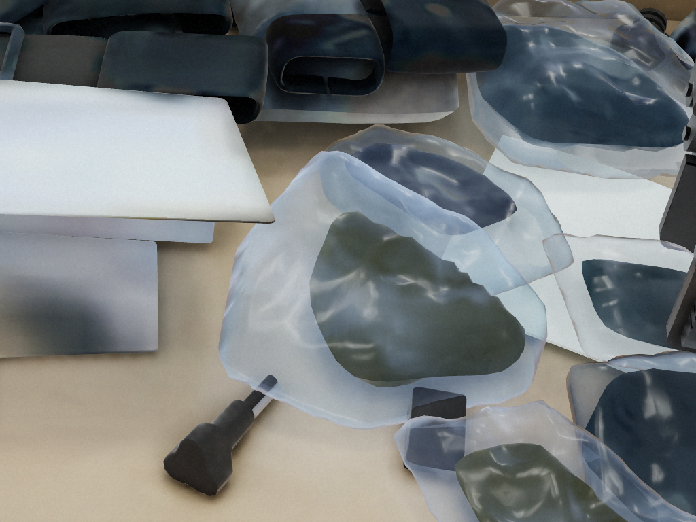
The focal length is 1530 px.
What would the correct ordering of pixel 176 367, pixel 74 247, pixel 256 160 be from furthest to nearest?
pixel 256 160, pixel 74 247, pixel 176 367

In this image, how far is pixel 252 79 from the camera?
532mm

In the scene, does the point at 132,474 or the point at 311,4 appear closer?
the point at 132,474

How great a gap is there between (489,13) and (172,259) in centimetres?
16.2

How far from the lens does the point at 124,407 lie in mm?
490

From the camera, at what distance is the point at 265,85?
53.8 cm

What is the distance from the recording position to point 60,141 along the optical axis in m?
0.476

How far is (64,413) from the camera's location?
48.4 cm

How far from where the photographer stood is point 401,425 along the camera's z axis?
0.502 metres

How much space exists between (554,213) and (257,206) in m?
0.170

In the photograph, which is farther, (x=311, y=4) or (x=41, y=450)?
(x=311, y=4)

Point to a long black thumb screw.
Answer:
(201,463)

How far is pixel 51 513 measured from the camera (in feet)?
1.491

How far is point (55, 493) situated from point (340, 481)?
8.8 centimetres

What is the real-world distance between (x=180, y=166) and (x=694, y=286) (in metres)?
0.169

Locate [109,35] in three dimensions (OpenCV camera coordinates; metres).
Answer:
(-0.092, -0.087, 0.593)

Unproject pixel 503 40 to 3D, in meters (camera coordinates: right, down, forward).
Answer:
(0.059, -0.084, 0.585)

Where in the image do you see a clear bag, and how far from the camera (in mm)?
[336,337], 487 mm

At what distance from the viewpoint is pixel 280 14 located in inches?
23.88
